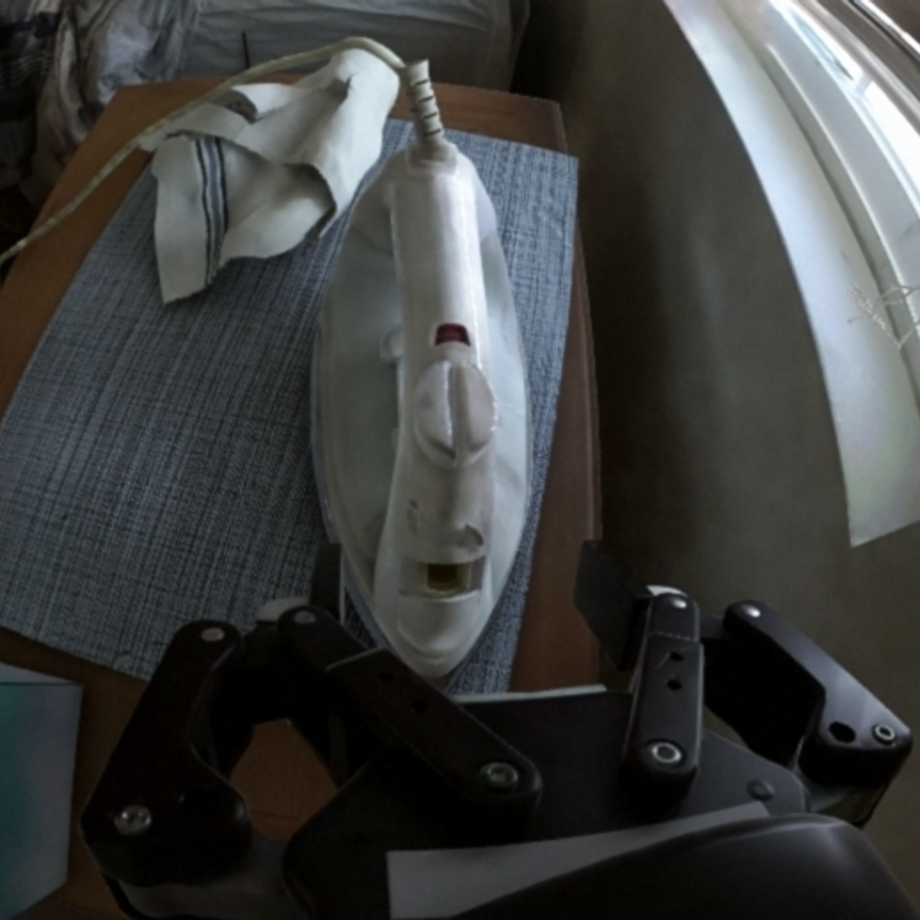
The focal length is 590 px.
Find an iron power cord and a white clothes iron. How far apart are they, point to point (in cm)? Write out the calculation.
Iron power cord: at (277, 64), depth ~ 20.4 cm
White clothes iron: at (425, 231), depth ~ 20.3 cm
Offset across the image ~ 11.2 cm
Depth offset = 20.4 - 20.3 = 0.1 cm
Total distance = sqrt(offset across the image**2 + depth offset**2) = sqrt(11.2**2 + 0.1**2) = 11.2 cm
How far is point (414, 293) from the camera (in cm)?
19.8
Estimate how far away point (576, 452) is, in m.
0.318
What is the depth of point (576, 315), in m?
0.346
